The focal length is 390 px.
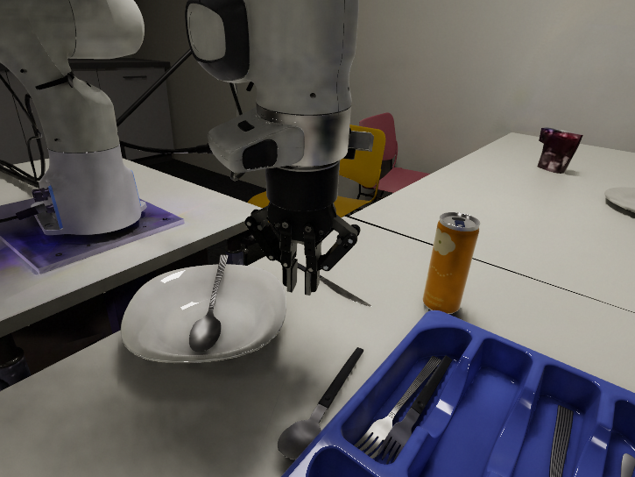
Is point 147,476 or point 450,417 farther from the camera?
point 450,417

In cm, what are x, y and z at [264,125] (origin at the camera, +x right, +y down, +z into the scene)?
(-4.6, -9.7, 33.8)

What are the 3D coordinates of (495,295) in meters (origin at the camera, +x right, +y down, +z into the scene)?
(0.298, 0.094, 0.656)

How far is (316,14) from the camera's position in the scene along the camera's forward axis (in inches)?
11.31

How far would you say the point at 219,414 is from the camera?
0.42 metres

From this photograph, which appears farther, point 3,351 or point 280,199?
point 3,351

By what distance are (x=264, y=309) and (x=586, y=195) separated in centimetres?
106.0

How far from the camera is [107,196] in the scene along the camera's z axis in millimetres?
681

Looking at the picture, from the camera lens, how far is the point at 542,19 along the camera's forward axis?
70.29 inches

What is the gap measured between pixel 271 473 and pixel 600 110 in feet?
6.83

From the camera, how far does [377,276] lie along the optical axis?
0.69 m

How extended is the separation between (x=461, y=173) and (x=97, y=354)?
3.792ft

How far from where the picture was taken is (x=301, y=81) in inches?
12.39

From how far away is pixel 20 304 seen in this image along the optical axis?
0.54 metres

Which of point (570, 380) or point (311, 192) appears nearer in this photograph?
point (311, 192)

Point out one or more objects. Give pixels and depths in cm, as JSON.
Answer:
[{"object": "orange drink can", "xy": [453, 246], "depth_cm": 54.9}, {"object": "spoon", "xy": [296, 439], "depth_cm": 39.8}, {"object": "fork", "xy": [399, 432], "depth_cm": 40.5}, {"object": "white plate", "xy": [631, 201], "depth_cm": 109.7}, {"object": "white bowl", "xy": [187, 292], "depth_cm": 59.4}]

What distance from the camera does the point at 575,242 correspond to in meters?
0.86

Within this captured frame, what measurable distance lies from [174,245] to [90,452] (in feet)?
1.29
